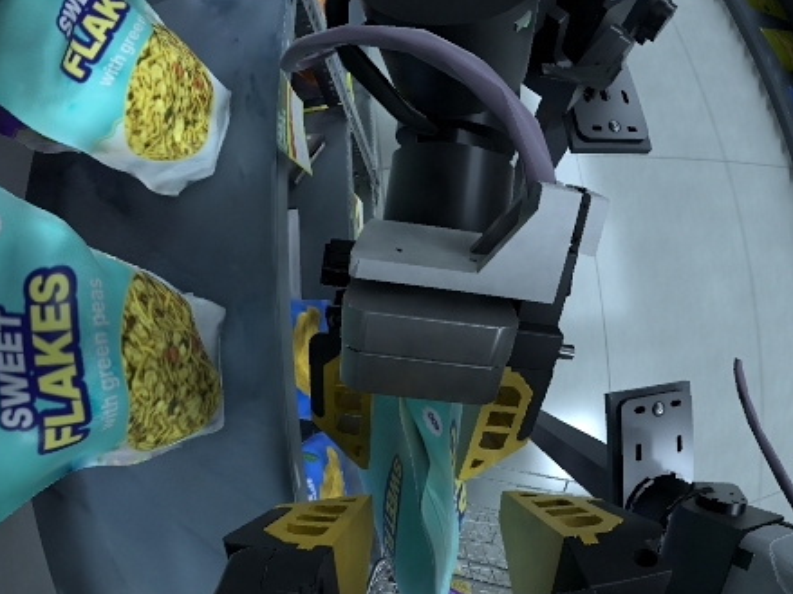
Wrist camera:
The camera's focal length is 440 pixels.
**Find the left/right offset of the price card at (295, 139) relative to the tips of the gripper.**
132 mm left to line up with the price card at (295, 139).

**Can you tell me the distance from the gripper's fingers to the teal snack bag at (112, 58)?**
The fingertips are 362 mm from the teal snack bag at (112, 58).

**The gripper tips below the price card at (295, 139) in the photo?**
Yes.

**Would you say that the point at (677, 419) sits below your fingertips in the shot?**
No.

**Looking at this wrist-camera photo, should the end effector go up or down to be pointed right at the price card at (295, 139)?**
Up in the wrist-cam view.

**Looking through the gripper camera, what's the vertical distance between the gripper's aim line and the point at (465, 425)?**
Looks like 9 mm up.

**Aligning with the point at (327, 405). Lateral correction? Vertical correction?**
44 mm left and 28 mm up in the end effector's frame.

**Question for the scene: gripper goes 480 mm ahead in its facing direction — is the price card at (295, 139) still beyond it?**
No.

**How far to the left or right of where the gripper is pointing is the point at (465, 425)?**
About 15 mm right.

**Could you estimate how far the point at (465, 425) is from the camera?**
Approximately 201 mm.

